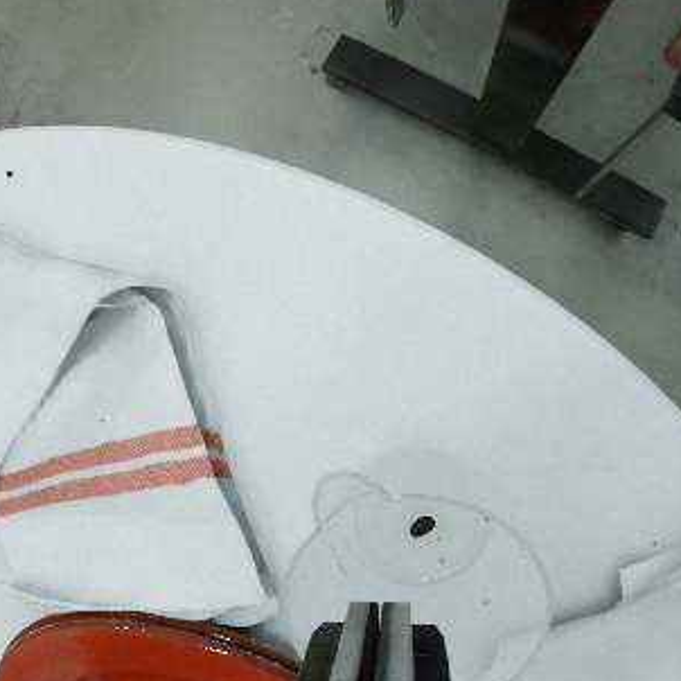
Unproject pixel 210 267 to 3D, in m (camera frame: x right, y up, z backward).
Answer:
(-0.058, 0.031, -0.259)

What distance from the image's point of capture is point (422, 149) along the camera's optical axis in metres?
0.95

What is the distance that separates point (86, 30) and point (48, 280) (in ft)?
3.51

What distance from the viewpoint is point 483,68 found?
92.8cm

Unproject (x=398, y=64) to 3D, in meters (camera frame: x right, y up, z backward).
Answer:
(0.087, 0.444, -0.875)

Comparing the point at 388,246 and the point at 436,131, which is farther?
the point at 436,131

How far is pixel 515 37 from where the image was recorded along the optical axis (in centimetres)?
49.4

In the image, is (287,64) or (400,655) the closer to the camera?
(400,655)

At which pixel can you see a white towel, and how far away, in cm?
(158, 533), 25.3 cm

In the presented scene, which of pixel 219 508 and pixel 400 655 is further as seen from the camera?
pixel 219 508

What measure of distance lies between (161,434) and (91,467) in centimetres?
4.4

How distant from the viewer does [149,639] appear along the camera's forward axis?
243mm

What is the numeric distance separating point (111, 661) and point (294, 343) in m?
0.19

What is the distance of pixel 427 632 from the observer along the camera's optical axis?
0.380ft

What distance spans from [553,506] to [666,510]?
0.06 meters

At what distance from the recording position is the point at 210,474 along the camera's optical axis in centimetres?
24.9

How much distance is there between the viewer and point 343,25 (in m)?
0.95

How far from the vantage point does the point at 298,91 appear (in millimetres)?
974
